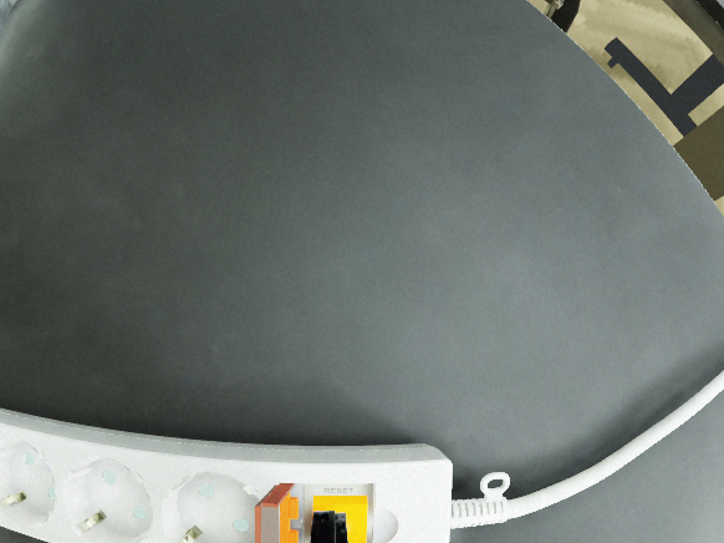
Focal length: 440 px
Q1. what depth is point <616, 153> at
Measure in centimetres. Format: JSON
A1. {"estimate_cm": 22.2}

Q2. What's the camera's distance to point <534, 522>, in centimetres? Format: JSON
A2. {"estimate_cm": 17.8}

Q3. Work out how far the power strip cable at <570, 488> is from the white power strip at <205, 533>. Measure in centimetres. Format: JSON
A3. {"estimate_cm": 15.2}

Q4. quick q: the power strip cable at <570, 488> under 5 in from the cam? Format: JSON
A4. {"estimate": false}

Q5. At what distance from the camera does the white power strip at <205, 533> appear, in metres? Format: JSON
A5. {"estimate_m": 0.146}

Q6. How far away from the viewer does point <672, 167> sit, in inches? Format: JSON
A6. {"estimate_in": 8.8}

